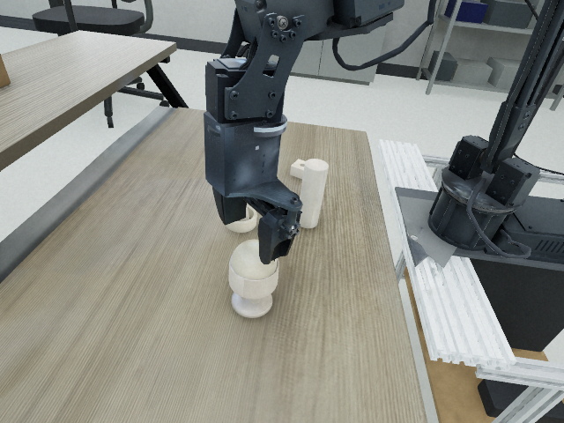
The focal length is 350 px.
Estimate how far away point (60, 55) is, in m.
0.549
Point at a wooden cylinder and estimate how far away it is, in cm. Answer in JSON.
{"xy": [315, 180], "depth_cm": 42.1}
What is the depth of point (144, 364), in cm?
30.1
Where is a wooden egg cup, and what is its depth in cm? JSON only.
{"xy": [246, 302], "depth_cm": 34.9}
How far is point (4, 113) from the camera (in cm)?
36.9
